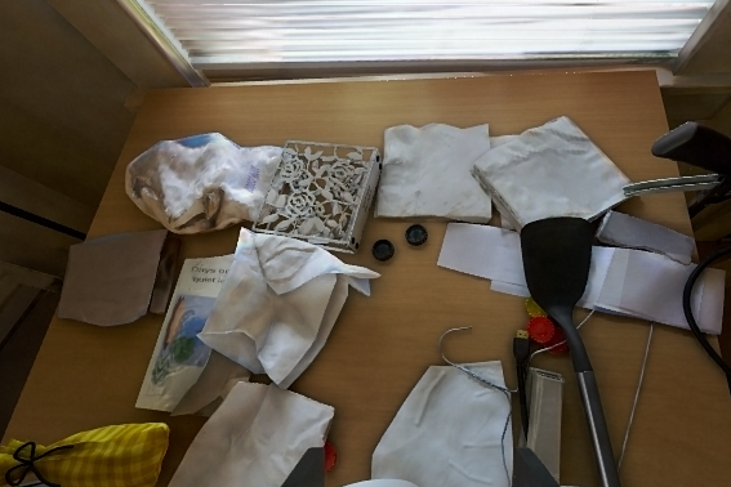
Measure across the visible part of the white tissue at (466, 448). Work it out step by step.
Actual span ≈ 13.3 cm
Edges: (396, 414), (504, 467)
Span in pixels = √((504 - 396)² + (467 - 414)²) = 120 px
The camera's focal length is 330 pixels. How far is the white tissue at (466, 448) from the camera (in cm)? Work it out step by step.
Depth = focal length · actual span / span in pixels = 330 · 13.3 / 120 = 36.6 cm
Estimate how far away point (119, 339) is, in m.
0.47
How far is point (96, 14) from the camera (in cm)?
53.6
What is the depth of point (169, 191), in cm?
47.8
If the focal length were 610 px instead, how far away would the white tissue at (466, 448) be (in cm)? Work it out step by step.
Depth = focal length · actual span / span in pixels = 610 · 13.3 / 120 = 67.6 cm
